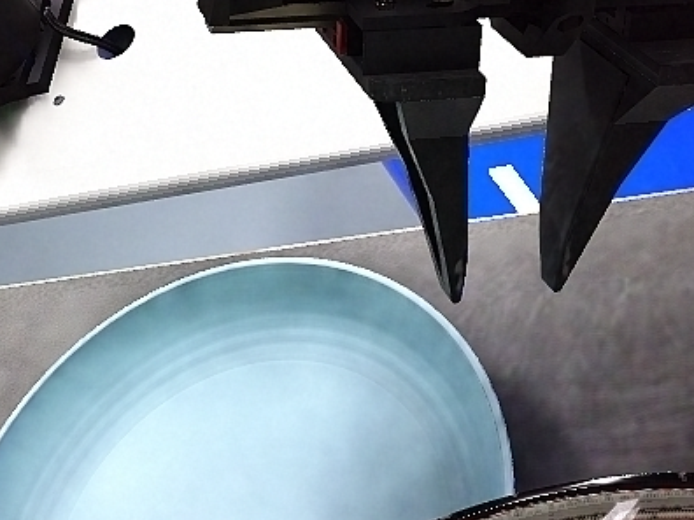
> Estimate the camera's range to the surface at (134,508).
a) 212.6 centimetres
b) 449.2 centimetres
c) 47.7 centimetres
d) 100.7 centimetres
c
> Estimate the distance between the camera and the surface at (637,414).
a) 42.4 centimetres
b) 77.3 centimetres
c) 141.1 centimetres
a
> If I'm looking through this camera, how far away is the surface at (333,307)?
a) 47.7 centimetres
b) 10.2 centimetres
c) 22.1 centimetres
a
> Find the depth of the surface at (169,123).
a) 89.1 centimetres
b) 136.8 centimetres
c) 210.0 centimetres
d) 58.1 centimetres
d
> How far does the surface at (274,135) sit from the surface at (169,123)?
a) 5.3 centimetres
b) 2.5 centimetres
a
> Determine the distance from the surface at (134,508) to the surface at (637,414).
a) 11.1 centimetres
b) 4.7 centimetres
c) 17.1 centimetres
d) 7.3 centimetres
c
